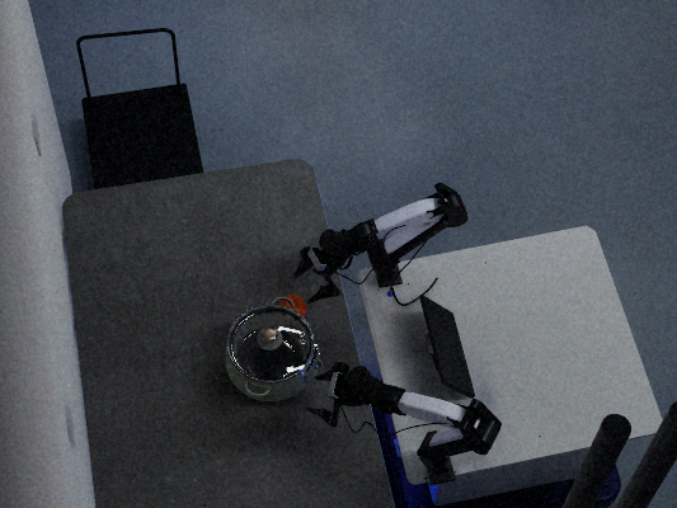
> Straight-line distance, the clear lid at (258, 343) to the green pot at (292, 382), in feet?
0.5
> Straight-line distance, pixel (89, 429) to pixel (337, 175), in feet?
5.5
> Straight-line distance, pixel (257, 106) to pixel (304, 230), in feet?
4.2
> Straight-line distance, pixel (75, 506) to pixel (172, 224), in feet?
4.0
